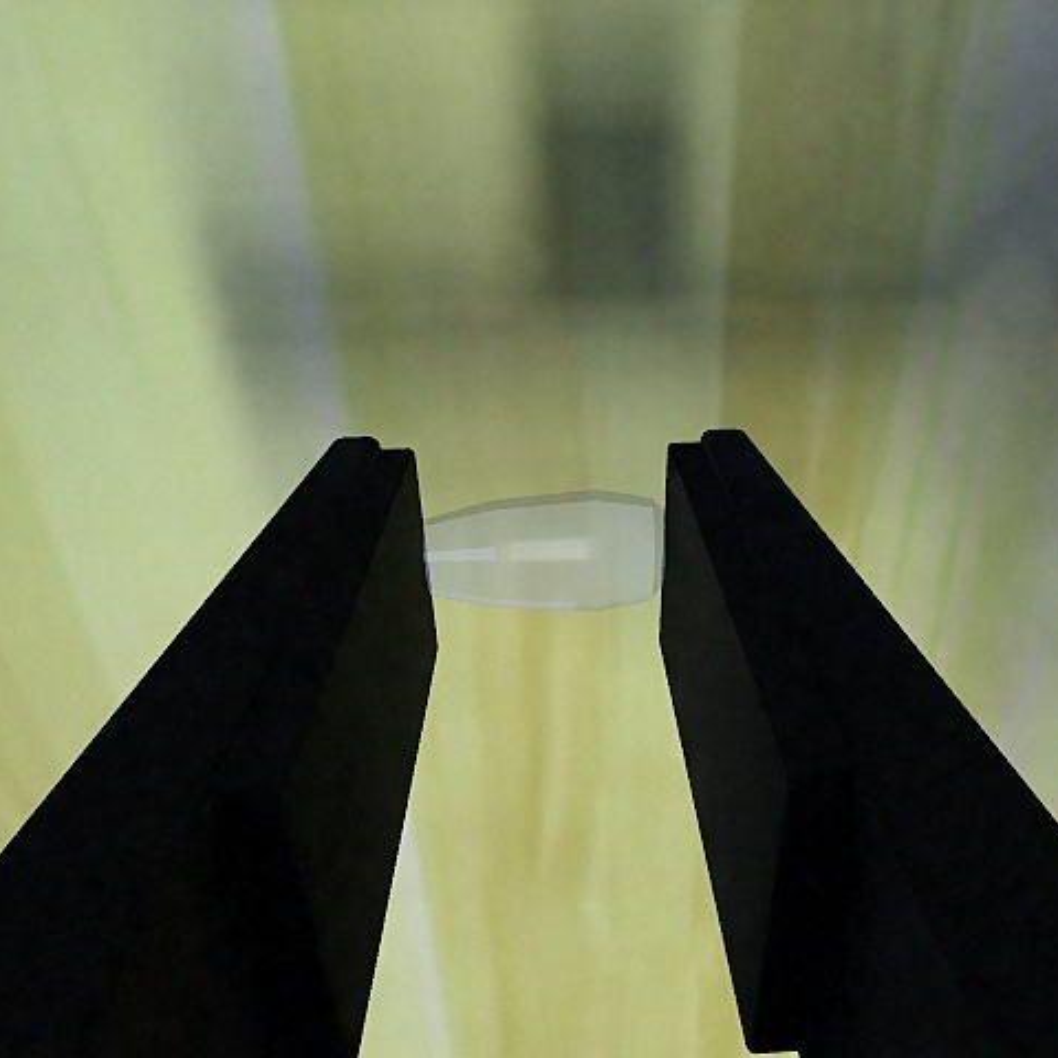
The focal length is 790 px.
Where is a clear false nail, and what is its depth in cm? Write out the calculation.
Location: (534, 545)
Edges: (423, 551), (665, 551)
Size in the image = 665 - 423 = 242 px
True size ≈ 2.2 cm
Distance = focal length · true size / size in the image = 790 · 2.2 / 242 = 7.2 cm
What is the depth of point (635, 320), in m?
0.161
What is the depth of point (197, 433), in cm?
16.8
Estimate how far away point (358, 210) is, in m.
0.150
